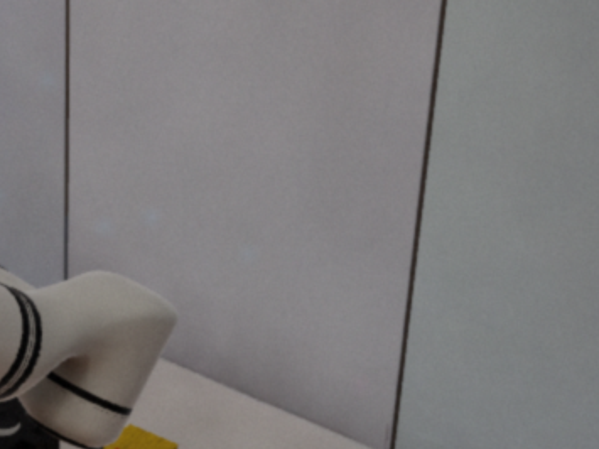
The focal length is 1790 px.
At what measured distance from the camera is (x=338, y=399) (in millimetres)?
1779

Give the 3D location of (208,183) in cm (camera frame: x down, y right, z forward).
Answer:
(-4.1, -9.0, 176.6)

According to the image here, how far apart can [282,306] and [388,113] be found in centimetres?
25.8

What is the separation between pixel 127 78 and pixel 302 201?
0.223 meters

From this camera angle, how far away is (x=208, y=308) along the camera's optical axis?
1829 millimetres

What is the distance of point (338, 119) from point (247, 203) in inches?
5.99

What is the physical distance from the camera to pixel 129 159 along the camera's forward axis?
181.3 cm

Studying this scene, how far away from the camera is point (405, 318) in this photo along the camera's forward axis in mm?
1697

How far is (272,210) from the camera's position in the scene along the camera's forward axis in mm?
1733

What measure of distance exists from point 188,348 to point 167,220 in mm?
145

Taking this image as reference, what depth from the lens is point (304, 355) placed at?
1.781 meters

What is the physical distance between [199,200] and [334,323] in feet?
0.603

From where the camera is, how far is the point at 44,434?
158.8cm

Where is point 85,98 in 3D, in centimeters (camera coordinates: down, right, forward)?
(-12.8, -21.8, 181.4)

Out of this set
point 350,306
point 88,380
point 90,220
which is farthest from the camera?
point 90,220

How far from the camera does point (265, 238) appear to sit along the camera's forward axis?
1.752 m

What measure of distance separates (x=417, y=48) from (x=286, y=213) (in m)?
0.240

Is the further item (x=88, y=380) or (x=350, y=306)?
(x=350, y=306)

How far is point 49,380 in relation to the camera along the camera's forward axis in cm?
112.6

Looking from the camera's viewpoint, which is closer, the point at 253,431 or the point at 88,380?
the point at 88,380

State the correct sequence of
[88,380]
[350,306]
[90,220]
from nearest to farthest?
[88,380] < [350,306] < [90,220]

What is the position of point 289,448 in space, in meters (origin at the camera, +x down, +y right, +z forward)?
(0.221, -0.010, 1.762)
